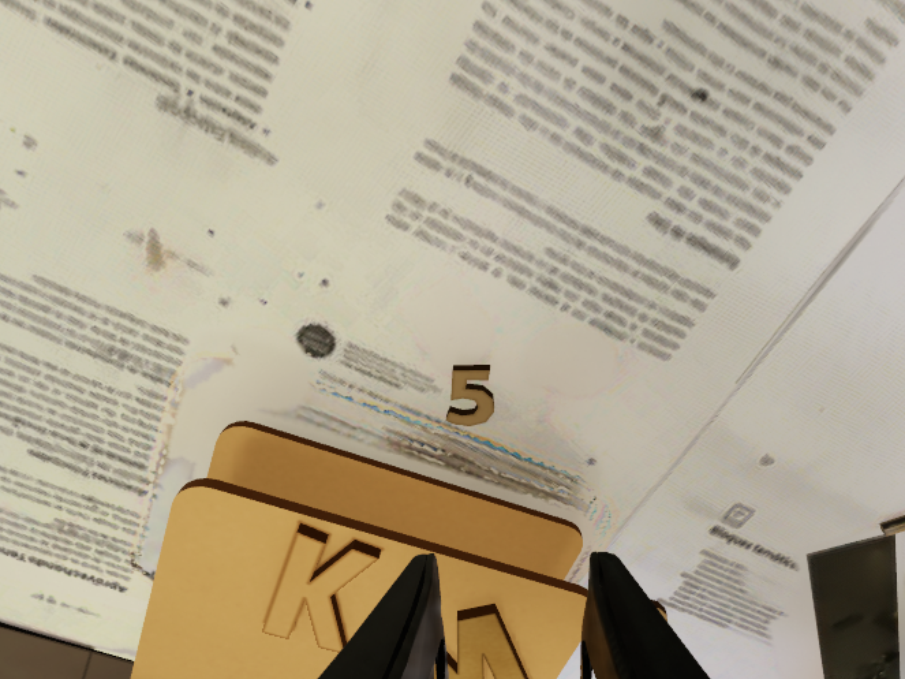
* **sideways and up-down fingertip shift to the dark grey rectangular plate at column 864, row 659:** Right by 11.3 centimeters / down by 9.8 centimeters.
* **remaining stroke from the jaw tips to the point at column 221, row 489:** 3.4 centimeters.
* **the point at column 221, row 489 left or right of hand:** Left.
* **left/right shift for the wooden number:** Left by 0.7 centimeters.
* **Up/down (gripper camera) from the tool axis to the point at column 511, row 175:** Up.
